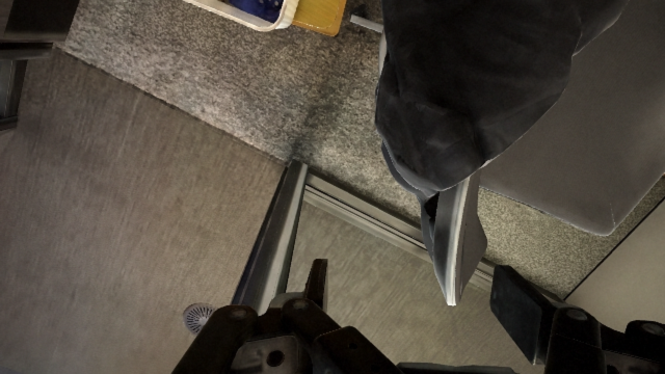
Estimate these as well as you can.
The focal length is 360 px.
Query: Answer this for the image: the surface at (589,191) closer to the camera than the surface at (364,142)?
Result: yes
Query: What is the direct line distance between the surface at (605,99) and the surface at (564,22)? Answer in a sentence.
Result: My estimate is 55.4 centimeters.
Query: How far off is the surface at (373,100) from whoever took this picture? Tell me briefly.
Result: Around 132.8 centimeters.
